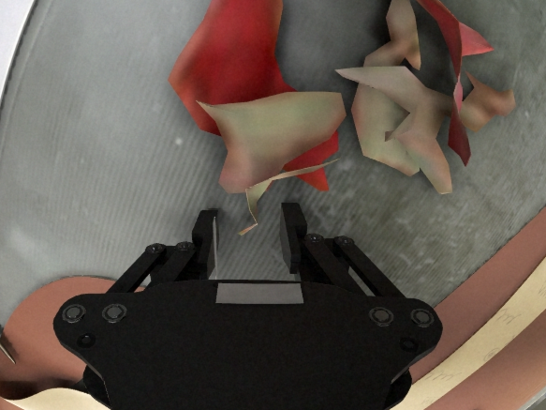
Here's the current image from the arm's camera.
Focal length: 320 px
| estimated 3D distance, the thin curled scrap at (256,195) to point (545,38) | 172 mm |
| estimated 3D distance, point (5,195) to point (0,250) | 43 mm |
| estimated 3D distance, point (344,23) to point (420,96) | 40 mm |
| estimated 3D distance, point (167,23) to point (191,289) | 95 mm |
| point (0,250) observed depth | 138 mm |
